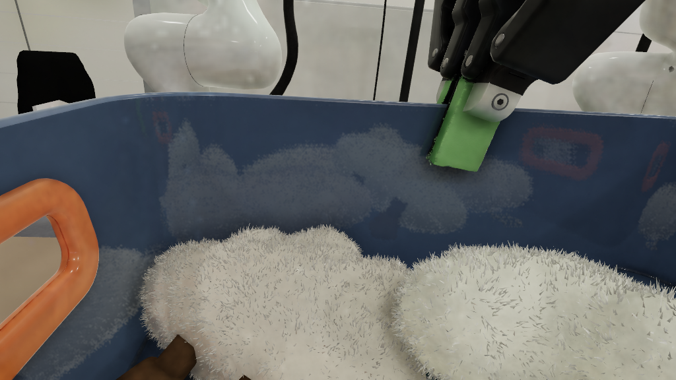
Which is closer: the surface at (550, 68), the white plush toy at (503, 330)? The white plush toy at (503, 330).
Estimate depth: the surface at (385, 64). 101.4 cm.
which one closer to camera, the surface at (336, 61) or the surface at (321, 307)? The surface at (321, 307).
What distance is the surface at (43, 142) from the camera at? 8.6 cm.
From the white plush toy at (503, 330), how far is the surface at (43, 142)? 11.5 cm.
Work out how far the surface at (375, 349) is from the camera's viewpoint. 8.5 cm.
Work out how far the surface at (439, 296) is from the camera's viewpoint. 7.3 cm.
